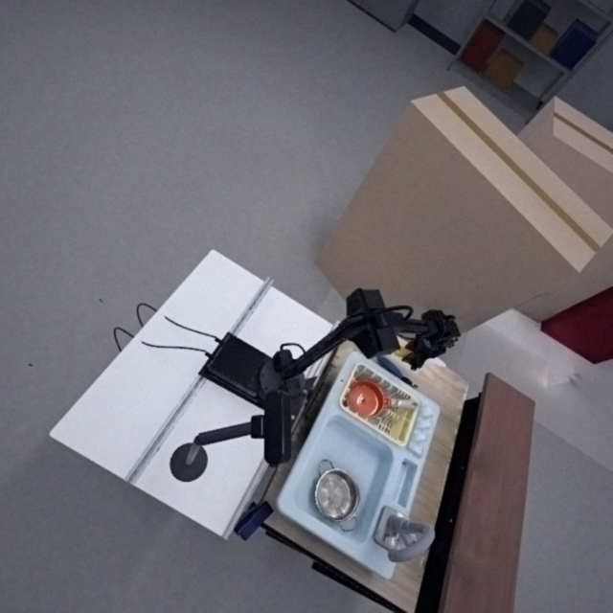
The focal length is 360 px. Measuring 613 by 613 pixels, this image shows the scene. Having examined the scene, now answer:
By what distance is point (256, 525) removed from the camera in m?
0.702

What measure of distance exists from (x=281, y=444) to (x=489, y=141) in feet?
4.262

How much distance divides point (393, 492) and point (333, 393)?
0.788 ft

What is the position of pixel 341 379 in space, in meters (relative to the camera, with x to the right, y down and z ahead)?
(0.082, 0.173, 0.845)

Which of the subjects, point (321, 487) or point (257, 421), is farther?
point (321, 487)

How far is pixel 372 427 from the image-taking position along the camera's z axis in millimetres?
808

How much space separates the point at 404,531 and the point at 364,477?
0.145 metres

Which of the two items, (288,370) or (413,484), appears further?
(413,484)

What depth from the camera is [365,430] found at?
2.655 ft

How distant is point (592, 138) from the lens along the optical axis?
5.547 ft

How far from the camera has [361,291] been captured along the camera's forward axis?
0.557 meters

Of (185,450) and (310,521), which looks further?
(185,450)

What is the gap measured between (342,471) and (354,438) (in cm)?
8.9

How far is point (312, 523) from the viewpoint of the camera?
0.690 m

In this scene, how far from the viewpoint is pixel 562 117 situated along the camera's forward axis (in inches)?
66.59

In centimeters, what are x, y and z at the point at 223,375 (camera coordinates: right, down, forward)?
(-17.8, 14.9, 77.2)

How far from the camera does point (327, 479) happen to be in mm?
791
